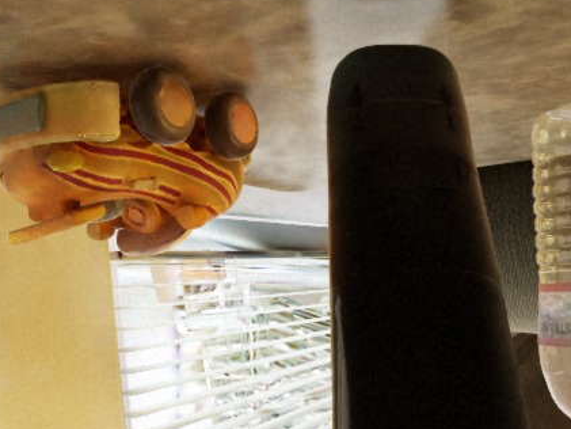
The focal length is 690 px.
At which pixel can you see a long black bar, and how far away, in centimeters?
(394, 363), 16.2 centimeters

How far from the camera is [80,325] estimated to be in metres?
0.52

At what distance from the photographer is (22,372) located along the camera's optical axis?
470 mm

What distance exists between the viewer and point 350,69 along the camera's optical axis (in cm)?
24.3

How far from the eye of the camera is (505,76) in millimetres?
321

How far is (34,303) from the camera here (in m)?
0.49

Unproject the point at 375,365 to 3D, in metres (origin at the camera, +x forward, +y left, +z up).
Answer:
(0.163, -0.022, -0.037)

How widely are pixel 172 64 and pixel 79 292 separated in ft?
0.95

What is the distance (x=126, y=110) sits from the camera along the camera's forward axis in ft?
0.96

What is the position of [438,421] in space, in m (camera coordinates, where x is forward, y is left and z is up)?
(0.150, -0.035, -0.048)

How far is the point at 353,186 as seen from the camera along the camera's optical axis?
0.21 metres

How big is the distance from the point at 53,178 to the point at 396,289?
0.15 metres

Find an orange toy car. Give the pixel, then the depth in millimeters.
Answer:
[72, 171], 269 millimeters

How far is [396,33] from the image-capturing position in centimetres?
26.3
